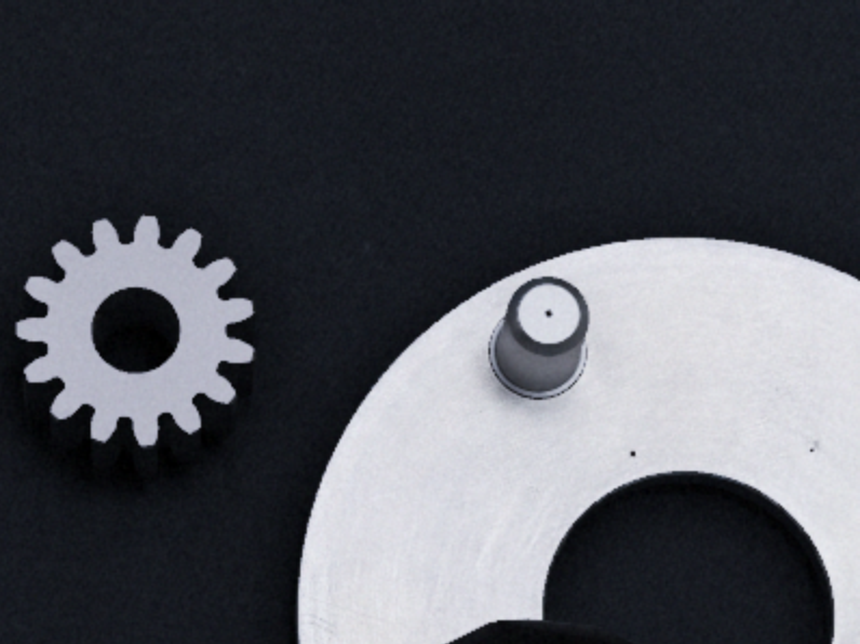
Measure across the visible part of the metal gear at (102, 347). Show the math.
Real span ≈ 4.2 cm
Edge pixels: (15, 347), (252, 347)
Span in the image = 252 - 15 = 237 px
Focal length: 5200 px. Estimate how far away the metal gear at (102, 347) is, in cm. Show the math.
Distance from the camera = focal length * real span / span in the image = 5200 * 4.2 / 237 = 92.2 cm
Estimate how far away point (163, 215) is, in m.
0.936
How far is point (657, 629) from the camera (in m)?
0.919
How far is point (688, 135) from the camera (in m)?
0.940
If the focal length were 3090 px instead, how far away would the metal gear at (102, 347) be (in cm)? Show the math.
Distance from the camera = focal length * real span / span in the image = 3090 * 4.2 / 237 = 54.8 cm
